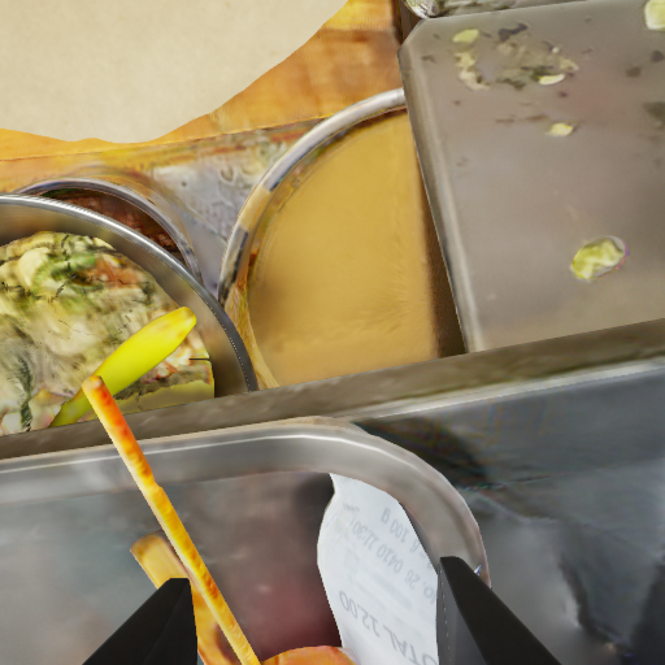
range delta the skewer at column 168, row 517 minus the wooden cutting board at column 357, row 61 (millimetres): -364
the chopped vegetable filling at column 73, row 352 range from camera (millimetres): 525
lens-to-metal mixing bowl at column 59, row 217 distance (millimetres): 473
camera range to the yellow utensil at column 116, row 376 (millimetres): 511
